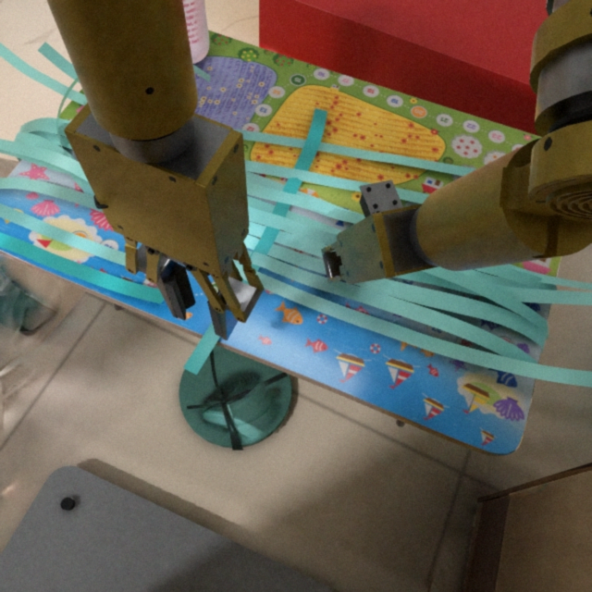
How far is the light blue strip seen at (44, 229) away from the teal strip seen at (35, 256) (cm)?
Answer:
3.4 centimeters.
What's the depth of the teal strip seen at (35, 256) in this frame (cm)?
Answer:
56.6 centimeters.
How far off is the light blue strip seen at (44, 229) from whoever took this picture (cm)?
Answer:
58.1 centimeters.
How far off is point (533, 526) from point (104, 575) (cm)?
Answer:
51.1 centimeters.
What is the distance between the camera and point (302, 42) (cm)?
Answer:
105.6 centimeters.
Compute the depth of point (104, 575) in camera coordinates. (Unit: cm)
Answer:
67.5 centimeters.
